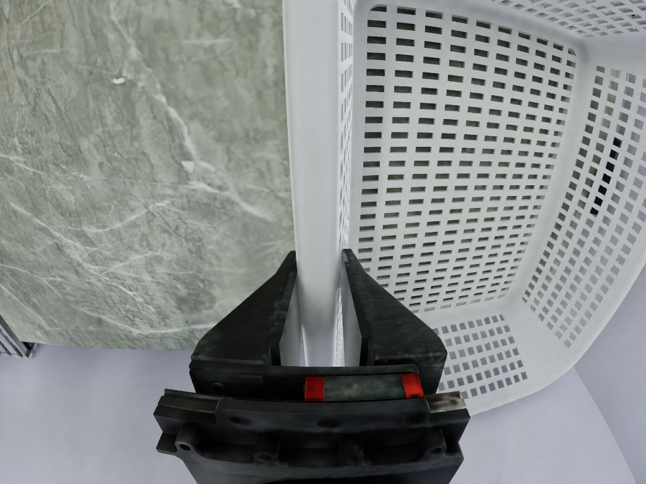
(1) Is point (496, 352) at a shallower depth than the white plastic basket at (330, 181)?
(1) Yes
(2) No
Solution: 2
(2) Is point (233, 454) at a shallower depth than point (575, 345)?
(1) Yes
(2) No
Solution: 1
(3) Is point (436, 303) at a shallower depth than point (314, 246)?
(1) Yes
(2) No
Solution: 2
(4) How far away from the viewer does point (568, 52) sit?
(1) 0.079 meters
(2) 0.166 meters
Solution: 2
(5) Find the depth of point (397, 201).
(1) 1.033 meters
(2) 0.108 meters
(3) 0.229 meters
(4) 0.487 meters
Solution: 3
(6) Can you measure point (314, 246) to the white plastic basket at (330, 181)? I need it in m.
Solution: 0.024 meters
